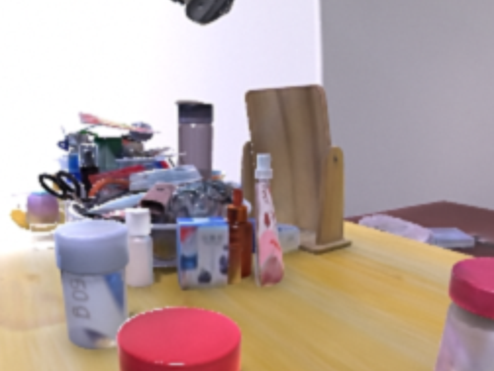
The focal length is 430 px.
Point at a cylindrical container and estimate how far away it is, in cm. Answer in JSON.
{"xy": [98, 295], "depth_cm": 30.8}
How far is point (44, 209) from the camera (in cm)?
57.7
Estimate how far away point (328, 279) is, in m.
0.46
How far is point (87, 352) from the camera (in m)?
0.31
